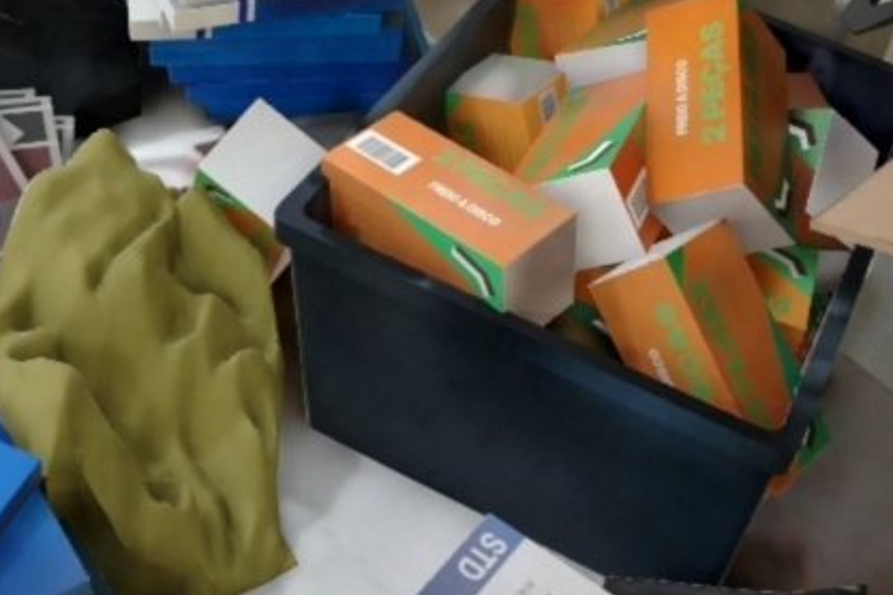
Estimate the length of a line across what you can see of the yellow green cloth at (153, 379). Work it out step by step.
True size ≈ 19.4 cm
Edges: (34, 175), (271, 579)
Size in pixels = √((271 − 34)² + (579 − 175)²) = 468 px
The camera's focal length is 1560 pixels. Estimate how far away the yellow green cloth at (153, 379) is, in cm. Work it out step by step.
Depth = focal length × true size / size in pixels = 1560 × 19.4 / 468 = 64.7 cm
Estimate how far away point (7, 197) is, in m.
0.672
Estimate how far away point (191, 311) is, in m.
0.665
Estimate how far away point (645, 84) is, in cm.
70.0
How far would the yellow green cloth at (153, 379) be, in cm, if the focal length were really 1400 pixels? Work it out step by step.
Depth = focal length × true size / size in pixels = 1400 × 19.4 / 468 = 58.0 cm
